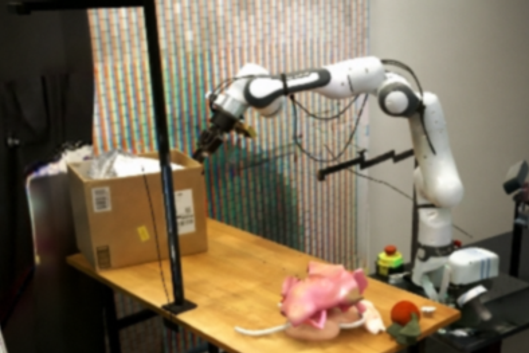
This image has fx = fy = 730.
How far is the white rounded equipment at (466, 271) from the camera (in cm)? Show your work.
Actual size ~ 26.0 cm
Opposite edges: (423, 287), (499, 261)
Size in the image = sqrt((499 - 423)**2 + (287 - 261)**2) = 80 px
Distance = focal length * actual size / size in the image = 730 * 26.0 / 80 = 237.2 cm
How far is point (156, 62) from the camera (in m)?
1.868
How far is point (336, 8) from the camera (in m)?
3.349
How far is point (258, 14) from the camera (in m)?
3.098
